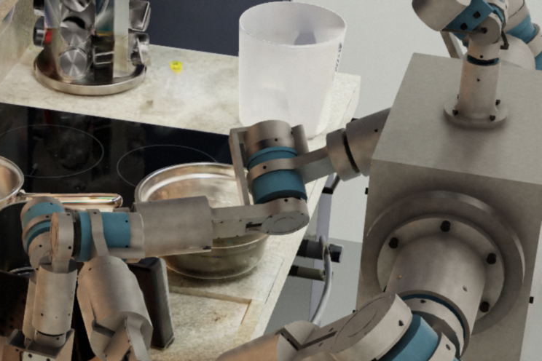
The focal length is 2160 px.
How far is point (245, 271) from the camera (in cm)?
307.3
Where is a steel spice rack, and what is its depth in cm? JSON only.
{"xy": [113, 60], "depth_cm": 355.1}
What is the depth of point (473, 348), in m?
2.310
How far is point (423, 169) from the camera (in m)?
2.216
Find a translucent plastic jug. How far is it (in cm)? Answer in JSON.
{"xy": [271, 34], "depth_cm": 348.9}
